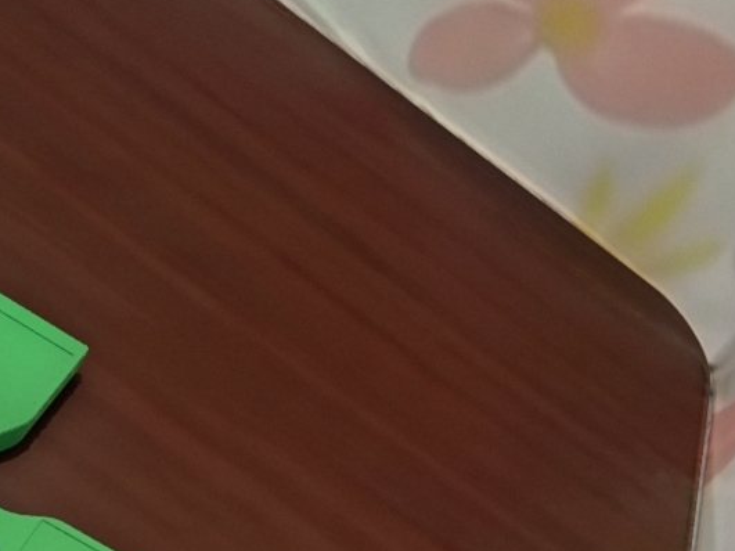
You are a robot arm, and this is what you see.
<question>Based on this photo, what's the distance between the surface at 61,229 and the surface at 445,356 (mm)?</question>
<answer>143</answer>
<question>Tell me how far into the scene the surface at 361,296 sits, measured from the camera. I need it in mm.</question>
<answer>371</answer>
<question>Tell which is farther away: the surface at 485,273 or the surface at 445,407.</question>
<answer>surface at 485,273</answer>
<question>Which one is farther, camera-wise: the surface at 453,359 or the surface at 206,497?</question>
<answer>surface at 453,359</answer>
